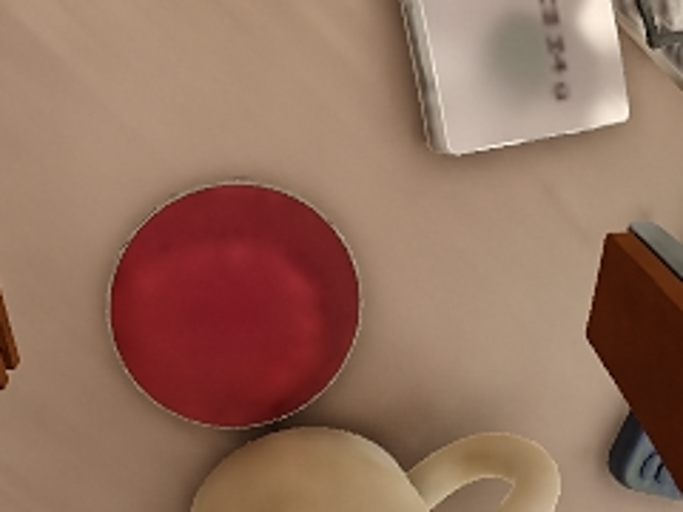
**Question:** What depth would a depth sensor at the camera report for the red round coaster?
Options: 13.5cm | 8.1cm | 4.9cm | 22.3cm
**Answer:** 22.3cm

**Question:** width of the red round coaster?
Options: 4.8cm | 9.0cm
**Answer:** 9.0cm

